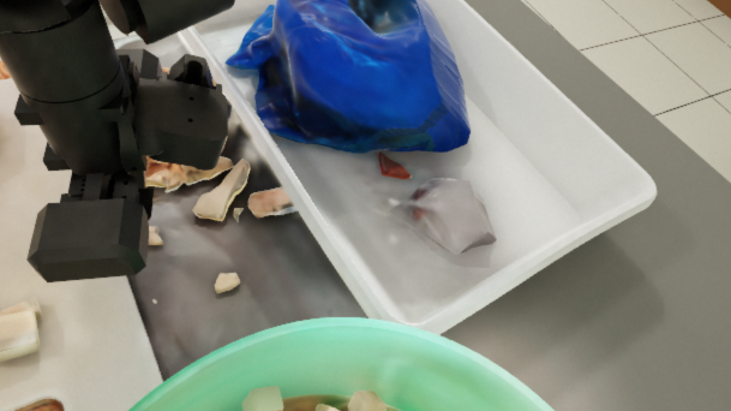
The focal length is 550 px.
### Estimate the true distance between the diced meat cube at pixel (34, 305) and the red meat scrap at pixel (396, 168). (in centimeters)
32.8 cm

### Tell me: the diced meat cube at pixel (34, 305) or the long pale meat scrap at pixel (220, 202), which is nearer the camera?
the diced meat cube

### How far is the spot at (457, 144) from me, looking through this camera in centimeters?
59.4 cm

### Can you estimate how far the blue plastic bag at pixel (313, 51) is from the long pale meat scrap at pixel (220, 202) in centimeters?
15.9 cm

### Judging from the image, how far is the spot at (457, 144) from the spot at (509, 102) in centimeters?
7.7 cm

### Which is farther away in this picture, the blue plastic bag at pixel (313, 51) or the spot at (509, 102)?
the spot at (509, 102)

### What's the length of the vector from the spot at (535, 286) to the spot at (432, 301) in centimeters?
10.6 cm

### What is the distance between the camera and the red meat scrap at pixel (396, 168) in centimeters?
55.2 cm

